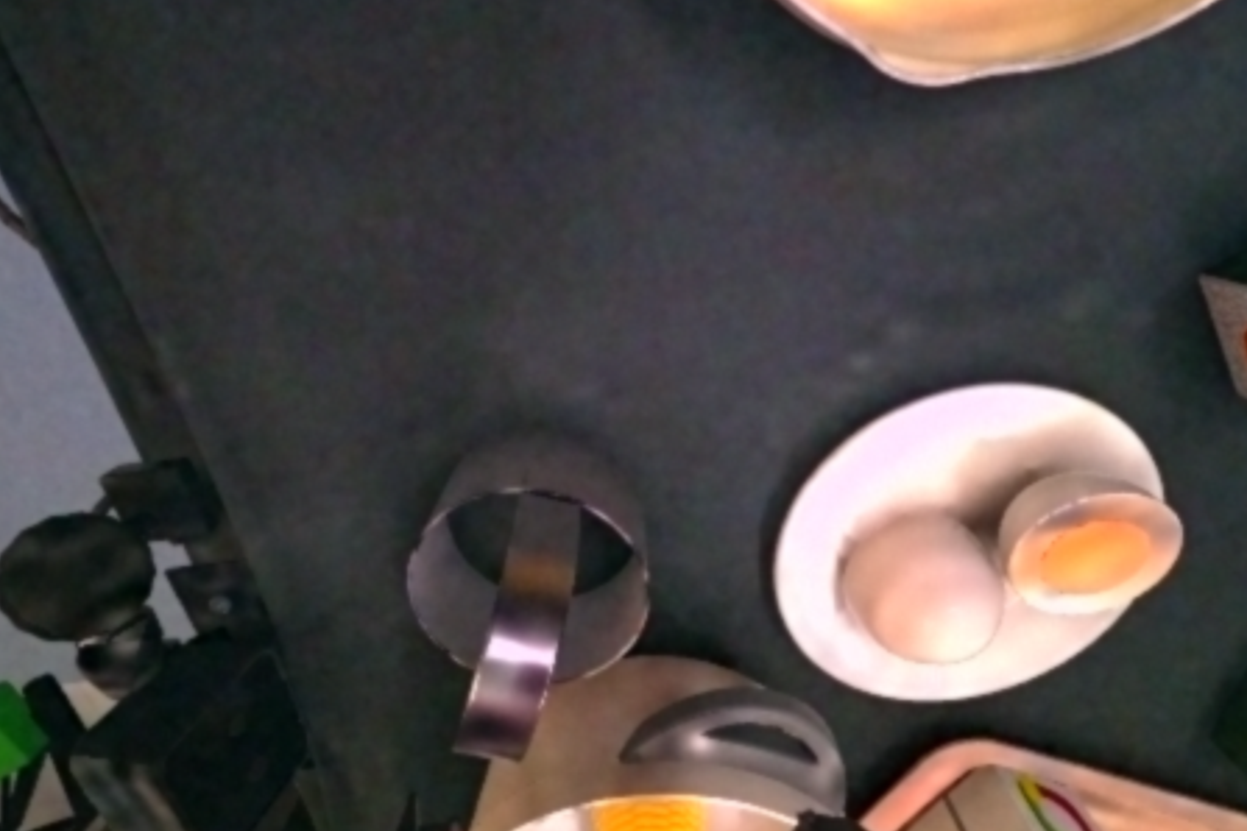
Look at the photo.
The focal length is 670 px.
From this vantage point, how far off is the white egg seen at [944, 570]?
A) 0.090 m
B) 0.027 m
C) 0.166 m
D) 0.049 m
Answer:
C)
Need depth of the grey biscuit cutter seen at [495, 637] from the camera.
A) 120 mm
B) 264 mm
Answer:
A)
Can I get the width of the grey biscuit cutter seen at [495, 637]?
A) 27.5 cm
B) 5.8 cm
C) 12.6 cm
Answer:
B)
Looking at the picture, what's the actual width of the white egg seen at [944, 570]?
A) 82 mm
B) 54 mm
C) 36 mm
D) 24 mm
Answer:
C)
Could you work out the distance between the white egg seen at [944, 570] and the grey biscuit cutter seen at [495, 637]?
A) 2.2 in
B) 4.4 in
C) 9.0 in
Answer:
B)
